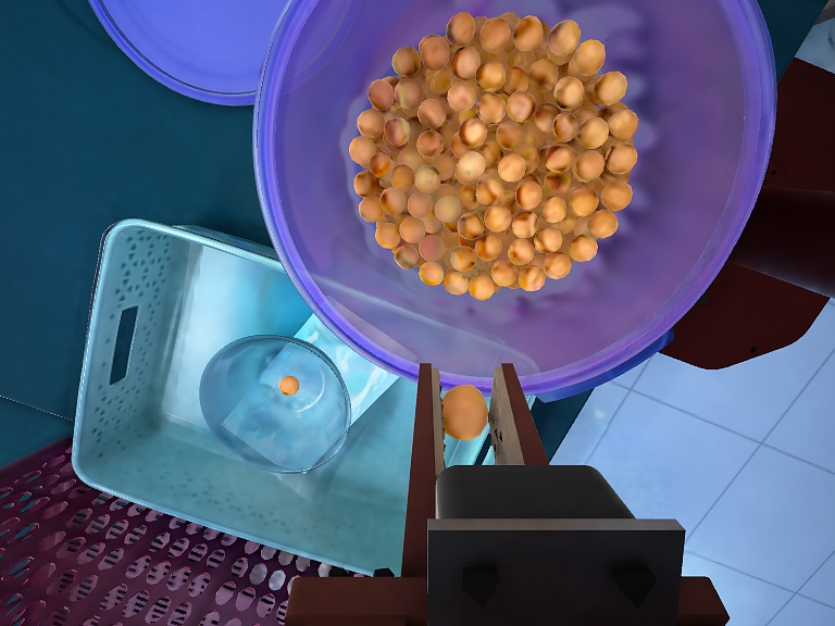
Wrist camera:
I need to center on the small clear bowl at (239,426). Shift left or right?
Left.
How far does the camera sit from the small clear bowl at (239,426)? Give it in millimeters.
Roughly 399 mm.
